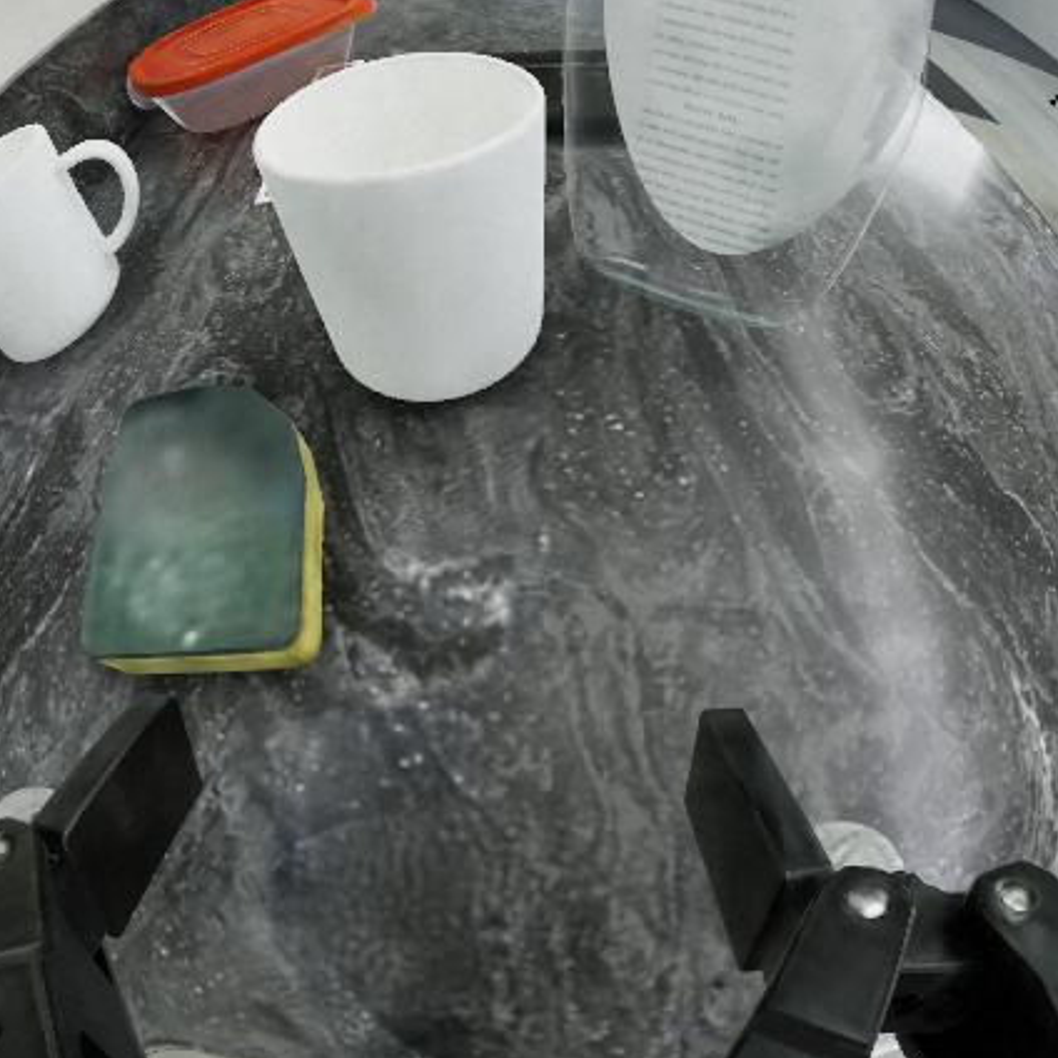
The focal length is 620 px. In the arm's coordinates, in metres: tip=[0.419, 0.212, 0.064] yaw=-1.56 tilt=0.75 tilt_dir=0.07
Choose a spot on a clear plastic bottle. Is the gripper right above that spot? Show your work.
Clear plastic bottle: at (799, 46)
Where the gripper would land: (475, 742)
Error right in the image ≈ 0.083 m
Error up in the image ≈ 0.129 m
Image right, in the arm's axes = (cos(yaw), sin(yaw)) = (cos(-1.56), sin(-1.56)) = (0.011, -1.000)
Image up, in the arm's axes = (-sin(yaw), cos(yaw)) = (1.000, 0.011)
Move = error right × image right + error up × image up = 0.083 × (0.011, -1.000) + 0.129 × (1.000, 0.011) = (0.130, -0.082) m
New position = tip + move = (0.419, 0.212) + (0.130, -0.082) = (0.549, 0.130) m
Distance to move = √(0.130² + (-0.082)²) = 0.154 m
Lined up (within 0.02 m)? 0.154 ≥ 0.02, so no
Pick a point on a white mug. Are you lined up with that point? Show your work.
White mug: at (440, 213)
Where the gripper would land: (475, 742)
Error right in the image ≈ -0.002 m
Error up in the image ≈ 0.103 m
Image right, in the arm's axes = (cos(yaw), sin(yaw)) = (cos(-1.56), sin(-1.56)) = (0.011, -1.000)
Image up, in the arm's axes = (-sin(yaw), cos(yaw)) = (1.000, 0.011)
Move = error right × image right + error up × image up = -0.002 × (0.011, -1.000) + 0.103 × (1.000, 0.011) = (0.103, 0.003) m
New position = tip + move = (0.419, 0.212) + (0.103, 0.003) = (0.522, 0.215) m
Distance to move = √(0.103² + 0.003²) = 0.103 m
Lined up (within 0.02 m)? 0.103 ≥ 0.02, so no
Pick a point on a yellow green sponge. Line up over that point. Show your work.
Yellow green sponge: at (170, 577)
Where the gripper would land: (475, 742)
Error right in the image ≈ -0.085 m
Error up in the image ≈ 0.038 m
Image right, in the arm's axes = (cos(yaw), sin(yaw)) = (cos(-1.56), sin(-1.56)) = (0.011, -1.000)
Image up, in the arm's axes = (-sin(yaw), cos(yaw)) = (1.000, 0.011)
Move = error right × image right + error up × image up = -0.085 × (0.011, -1.000) + 0.038 × (1.000, 0.011) = (0.037, 0.085) m
New position = tip + move = (0.419, 0.212) + (0.037, 0.085) = (0.456, 0.297) m
Distance to move = √(0.037² + 0.085²) = 0.093 m
Lined up before the move (within 0.02 m)? 0.093 ≥ 0.02, so no
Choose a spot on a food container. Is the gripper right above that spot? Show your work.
Food container: at (228, 108)
Where the gripper would land: (475, 742)
Error right in the image ≈ -0.158 m
Error up in the image ≈ 0.335 m
Image right, in the arm's axes = (cos(yaw), sin(yaw)) = (cos(-1.56), sin(-1.56)) = (0.011, -1.000)
Image up, in the arm's axes = (-sin(yaw), cos(yaw)) = (1.000, 0.011)
Move = error right × image right + error up × image up = -0.158 × (0.011, -1.000) + 0.335 × (1.000, 0.011) = (0.333, 0.162) m
New position = tip + move = (0.419, 0.212) + (0.333, 0.162) = (0.752, 0.374) m
Distance to move = √(0.333² + 0.162²) = 0.370 m
Lined up (within 0.02 m)? 0.370 ≥ 0.02, so no
